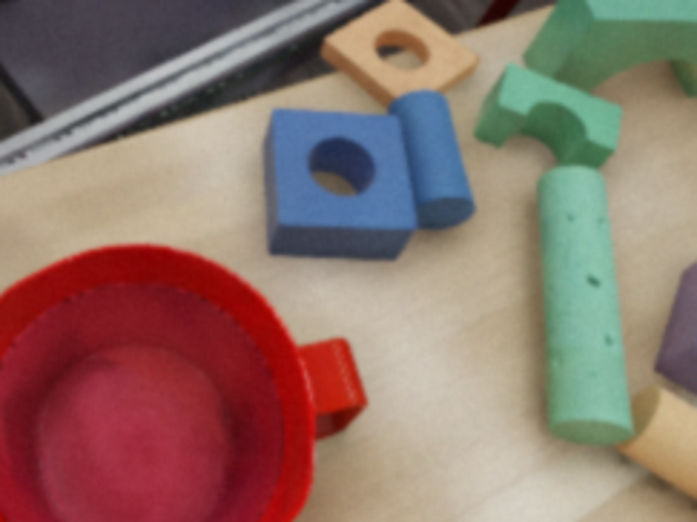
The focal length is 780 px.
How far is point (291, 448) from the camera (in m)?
0.32
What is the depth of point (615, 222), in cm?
47.8
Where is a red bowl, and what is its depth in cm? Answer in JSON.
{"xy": [139, 491], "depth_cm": 35.0}
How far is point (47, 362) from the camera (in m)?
0.36
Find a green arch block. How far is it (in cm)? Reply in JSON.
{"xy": [649, 18], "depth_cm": 46.9}
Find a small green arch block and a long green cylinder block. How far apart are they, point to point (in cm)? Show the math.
Small green arch block: pixel (523, 93), depth ≈ 47.5 cm
Long green cylinder block: pixel (575, 213), depth ≈ 43.3 cm
Offset in the image plane ≈ 7.3 cm
Depth offset = 47.5 - 43.3 = 4.2 cm
Straight-line distance = √(offset in the image plane² + depth offset²) = √(7.3² + 4.2²) = 8.4 cm
